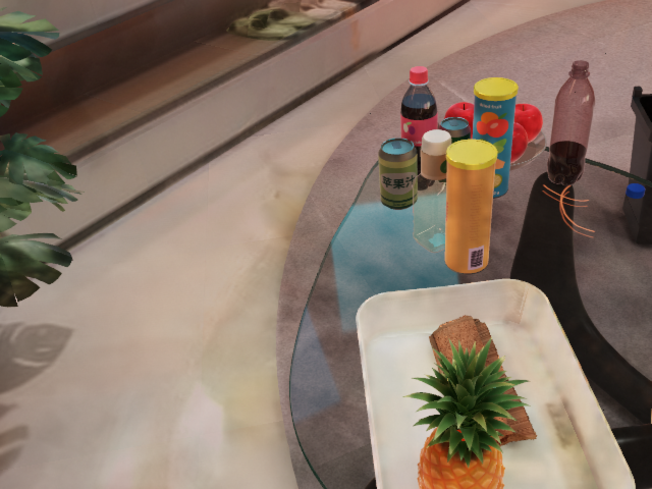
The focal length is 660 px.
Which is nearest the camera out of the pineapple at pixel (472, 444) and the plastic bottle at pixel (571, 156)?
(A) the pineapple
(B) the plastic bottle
A
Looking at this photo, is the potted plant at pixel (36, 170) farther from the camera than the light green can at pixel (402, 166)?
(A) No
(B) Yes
A
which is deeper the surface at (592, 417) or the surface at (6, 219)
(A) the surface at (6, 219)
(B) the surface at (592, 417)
A
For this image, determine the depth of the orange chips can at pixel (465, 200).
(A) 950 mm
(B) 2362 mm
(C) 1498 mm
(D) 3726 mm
A
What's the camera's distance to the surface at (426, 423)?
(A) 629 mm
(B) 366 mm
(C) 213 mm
A
